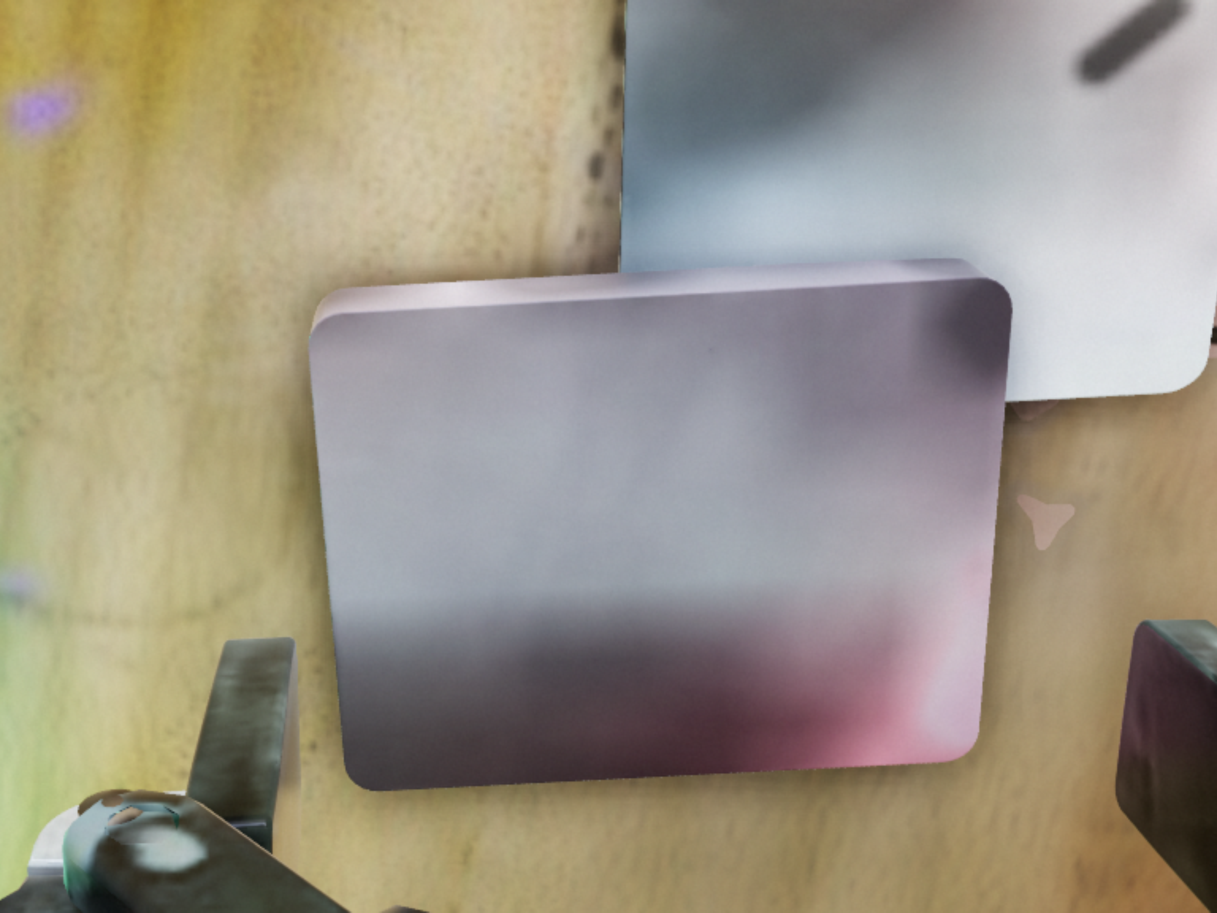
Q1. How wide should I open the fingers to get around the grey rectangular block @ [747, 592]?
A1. 7.6 centimeters

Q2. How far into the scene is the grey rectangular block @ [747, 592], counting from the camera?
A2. 17.9 centimeters

